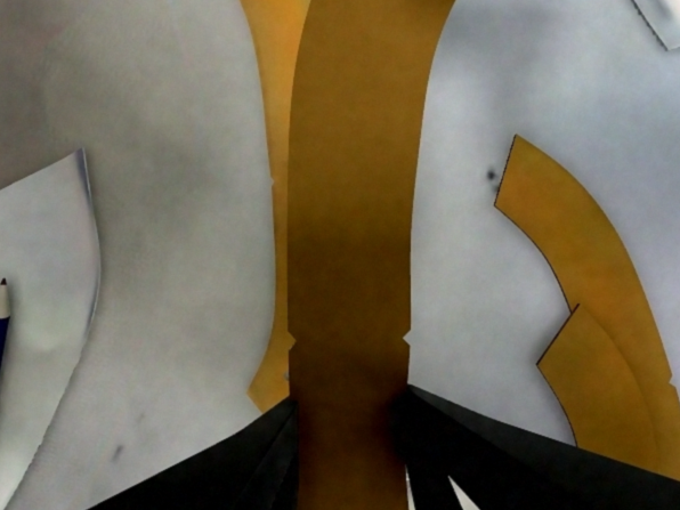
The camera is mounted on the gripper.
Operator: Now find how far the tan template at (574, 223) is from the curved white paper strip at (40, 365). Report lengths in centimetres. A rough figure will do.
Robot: 24 centimetres
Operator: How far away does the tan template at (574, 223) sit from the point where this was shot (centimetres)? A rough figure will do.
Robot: 12 centimetres
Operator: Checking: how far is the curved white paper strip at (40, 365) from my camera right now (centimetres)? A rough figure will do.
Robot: 14 centimetres
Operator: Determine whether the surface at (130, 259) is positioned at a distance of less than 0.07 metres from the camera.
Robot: no
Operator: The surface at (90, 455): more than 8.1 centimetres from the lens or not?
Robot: yes
